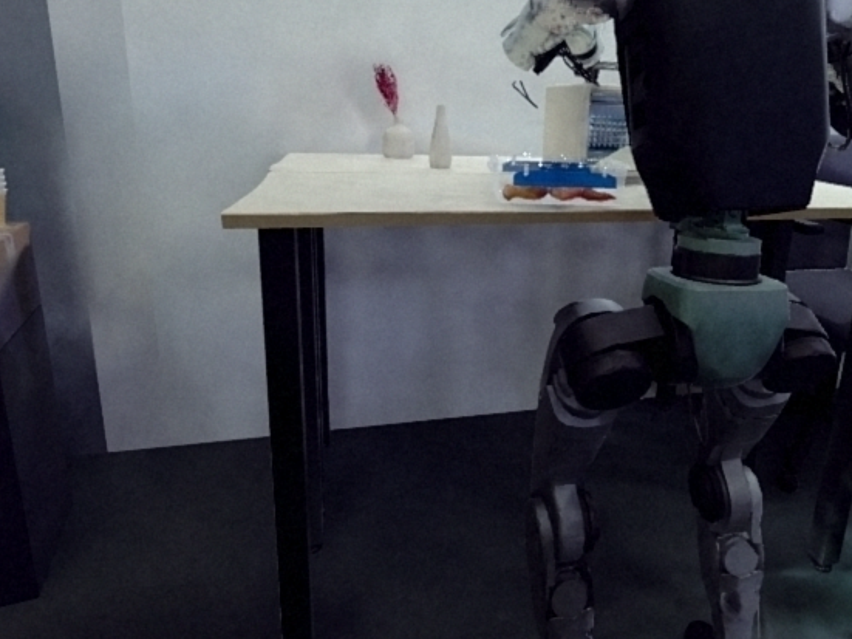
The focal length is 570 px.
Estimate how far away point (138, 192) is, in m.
1.350
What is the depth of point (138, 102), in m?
1.307
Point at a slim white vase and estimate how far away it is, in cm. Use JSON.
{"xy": [439, 130], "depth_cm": 118.4}
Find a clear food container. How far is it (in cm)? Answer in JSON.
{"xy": [509, 180], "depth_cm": 81.2}
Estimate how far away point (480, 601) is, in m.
1.084
